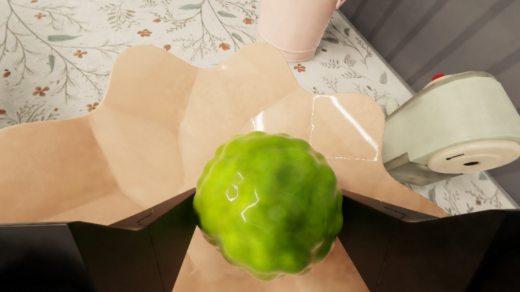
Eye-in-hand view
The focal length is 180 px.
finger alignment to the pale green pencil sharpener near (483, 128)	Right by 15.3 cm and up by 3.9 cm
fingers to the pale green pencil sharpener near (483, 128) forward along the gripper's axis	1.9 cm
